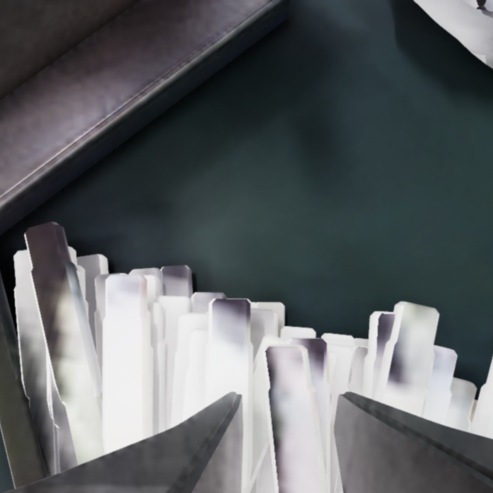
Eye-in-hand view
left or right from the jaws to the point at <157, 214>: Left
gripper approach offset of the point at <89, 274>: 5.8 cm
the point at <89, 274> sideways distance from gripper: Left by 5.9 cm
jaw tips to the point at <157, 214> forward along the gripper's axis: 7.9 cm
